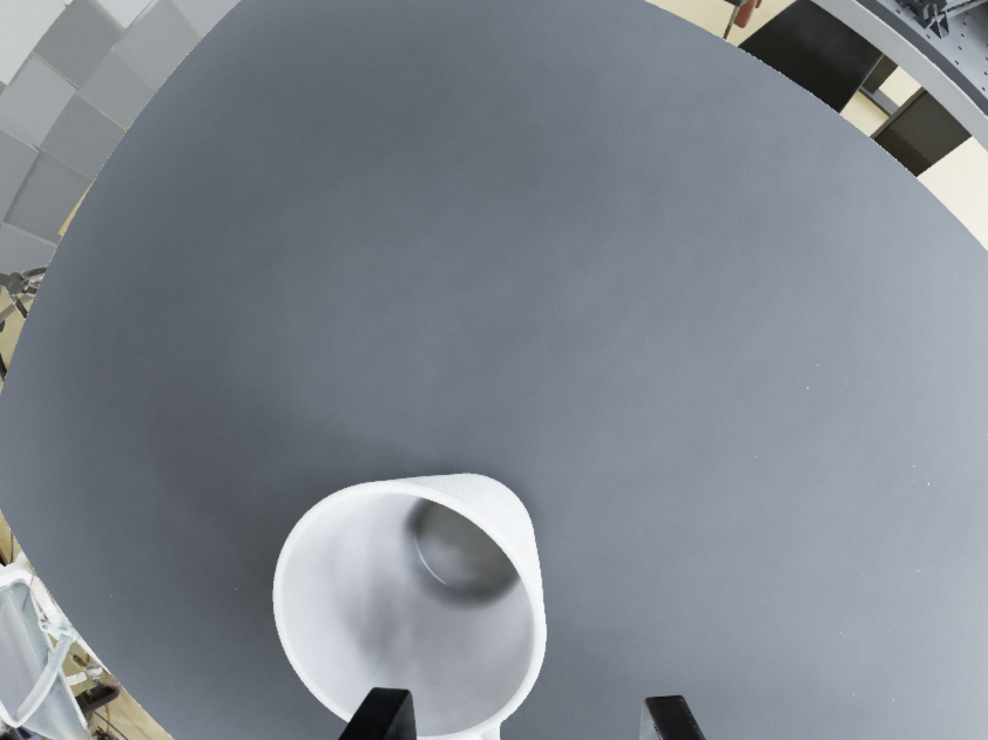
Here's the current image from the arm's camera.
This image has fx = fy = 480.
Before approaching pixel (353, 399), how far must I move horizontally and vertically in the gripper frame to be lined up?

102 mm to the left / 74 mm up.

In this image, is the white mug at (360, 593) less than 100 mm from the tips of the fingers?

No.

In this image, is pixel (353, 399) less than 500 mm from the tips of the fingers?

Yes.

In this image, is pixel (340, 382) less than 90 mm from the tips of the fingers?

No.

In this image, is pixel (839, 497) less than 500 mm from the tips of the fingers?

Yes.

